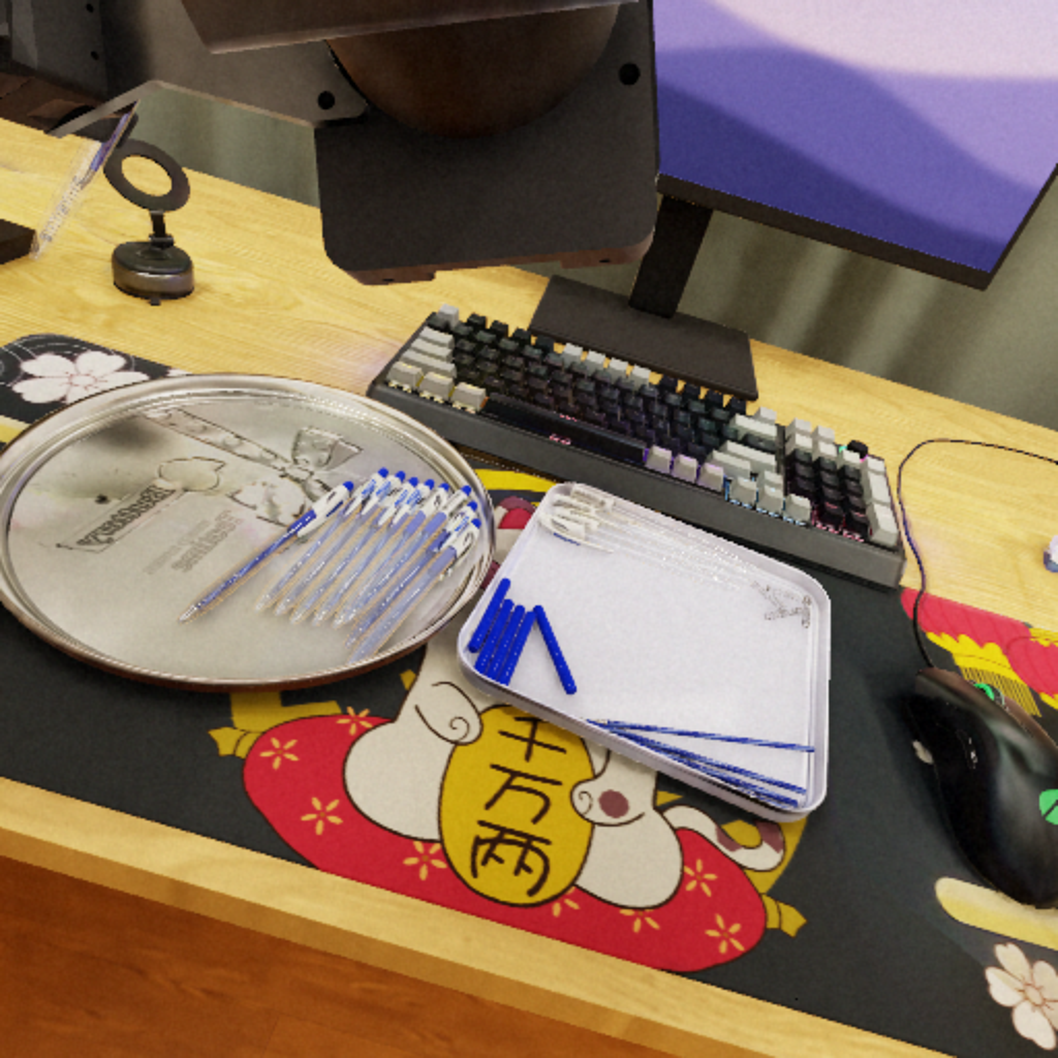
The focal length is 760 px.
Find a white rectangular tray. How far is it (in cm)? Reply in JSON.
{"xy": [695, 631], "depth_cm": 42.7}
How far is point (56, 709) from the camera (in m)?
0.304
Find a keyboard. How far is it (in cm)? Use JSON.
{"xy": [846, 494], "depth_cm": 54.1}
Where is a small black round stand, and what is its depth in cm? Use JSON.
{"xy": [147, 277], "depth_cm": 57.1}
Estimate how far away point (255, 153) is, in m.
0.860
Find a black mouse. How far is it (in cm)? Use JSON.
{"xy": [1009, 773], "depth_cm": 34.9}
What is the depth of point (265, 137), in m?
0.856
